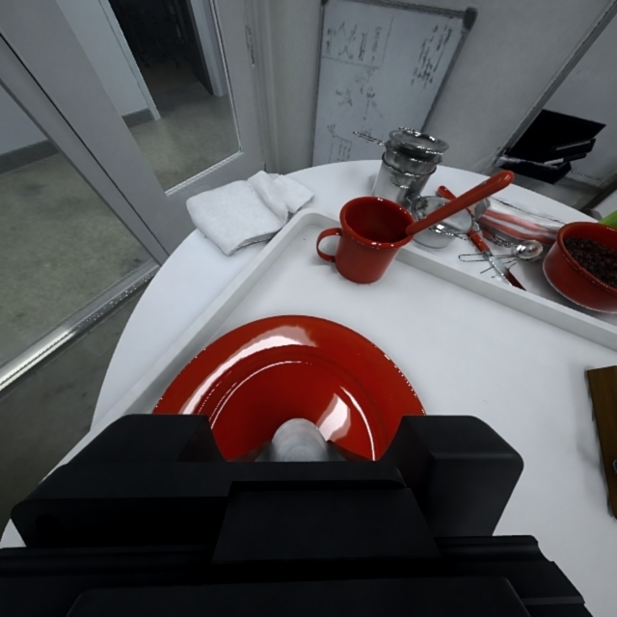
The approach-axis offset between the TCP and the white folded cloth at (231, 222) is 23.6 centimeters.
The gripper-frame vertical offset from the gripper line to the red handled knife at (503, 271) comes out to 9.6 centimeters up.
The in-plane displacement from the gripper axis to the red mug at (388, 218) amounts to 12.2 centimeters to the right and 17.0 centimeters up.
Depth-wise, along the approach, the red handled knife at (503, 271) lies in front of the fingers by 20.7 centimeters.
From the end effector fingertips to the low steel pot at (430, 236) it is 34.7 centimeters.
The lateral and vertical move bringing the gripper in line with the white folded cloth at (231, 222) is 10.4 centimeters to the left and 17.1 centimeters up.
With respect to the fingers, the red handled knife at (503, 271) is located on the right.
